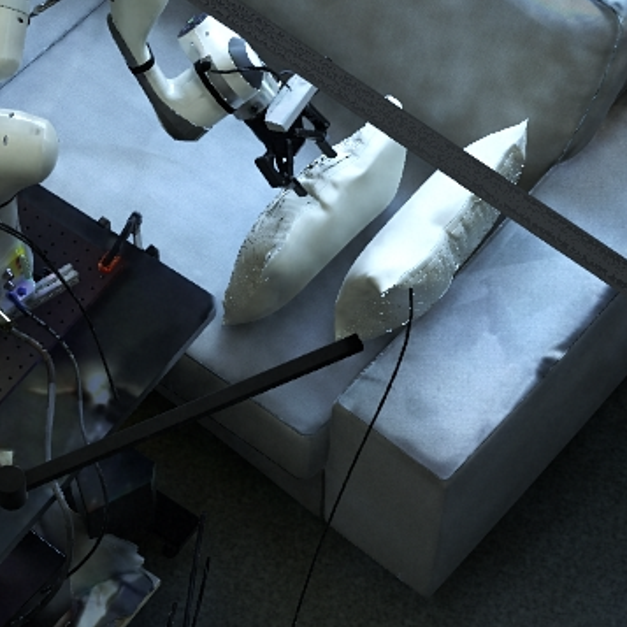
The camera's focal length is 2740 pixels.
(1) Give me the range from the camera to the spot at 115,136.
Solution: 15.9 ft.
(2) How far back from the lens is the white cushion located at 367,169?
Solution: 14.8 ft.
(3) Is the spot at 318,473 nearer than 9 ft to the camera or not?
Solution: No.
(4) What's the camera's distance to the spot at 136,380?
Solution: 13.9 ft.
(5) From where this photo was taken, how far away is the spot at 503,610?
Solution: 15.9 ft.
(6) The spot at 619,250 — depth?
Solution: 15.3 ft.
